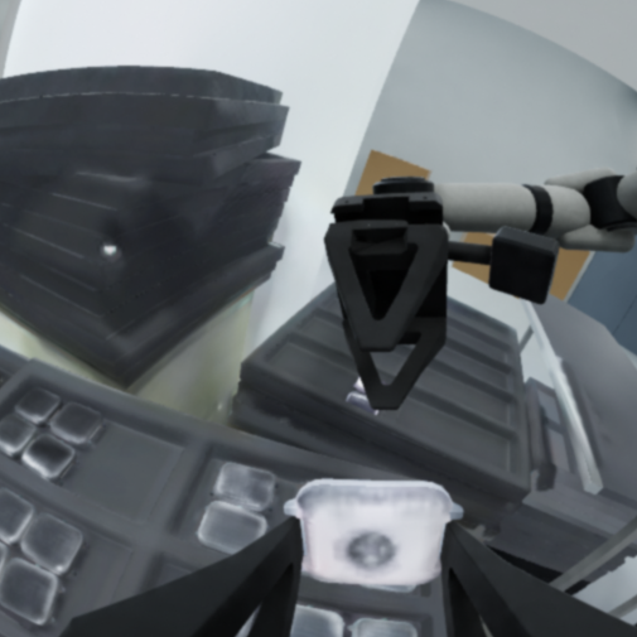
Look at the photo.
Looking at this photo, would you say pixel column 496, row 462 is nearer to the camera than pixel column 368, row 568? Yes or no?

No.

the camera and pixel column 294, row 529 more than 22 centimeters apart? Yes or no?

No.

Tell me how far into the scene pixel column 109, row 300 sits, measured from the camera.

Approx. 34.5 centimeters.

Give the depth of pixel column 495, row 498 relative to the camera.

Approx. 40.8 centimeters.

